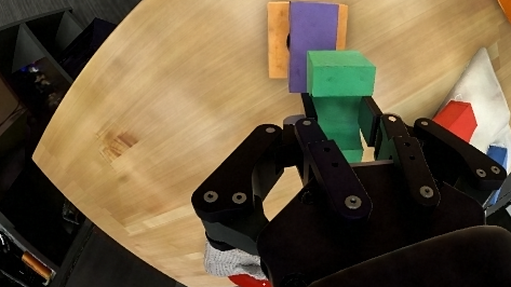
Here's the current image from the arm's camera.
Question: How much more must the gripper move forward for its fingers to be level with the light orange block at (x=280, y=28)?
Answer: 7.6 centimeters.

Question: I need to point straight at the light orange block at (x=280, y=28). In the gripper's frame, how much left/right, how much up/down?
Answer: 3.7 centimeters left, then 3.9 centimeters up.

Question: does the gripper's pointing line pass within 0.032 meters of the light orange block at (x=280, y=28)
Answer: No.

